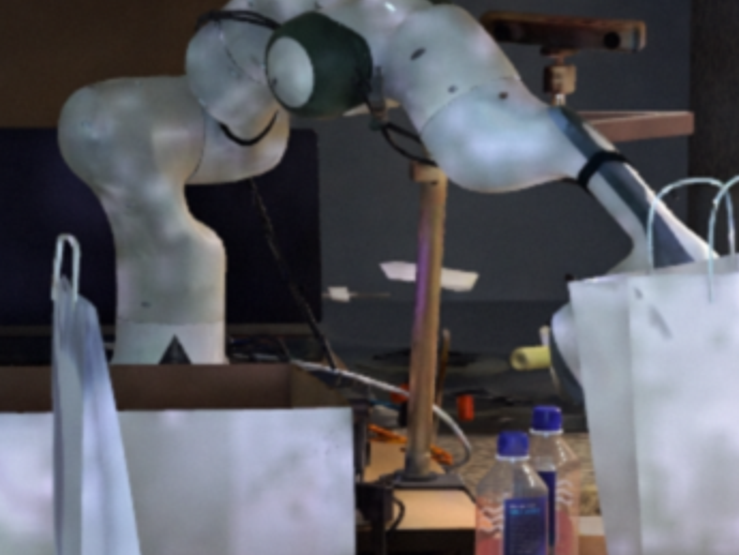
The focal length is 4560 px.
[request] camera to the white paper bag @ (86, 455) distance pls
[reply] 3.48m
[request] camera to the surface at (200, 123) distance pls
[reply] 4.61m
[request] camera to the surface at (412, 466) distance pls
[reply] 4.84m
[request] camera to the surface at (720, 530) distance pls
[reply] 4.01m
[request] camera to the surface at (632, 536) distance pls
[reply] 4.09m
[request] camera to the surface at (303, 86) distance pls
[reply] 4.32m
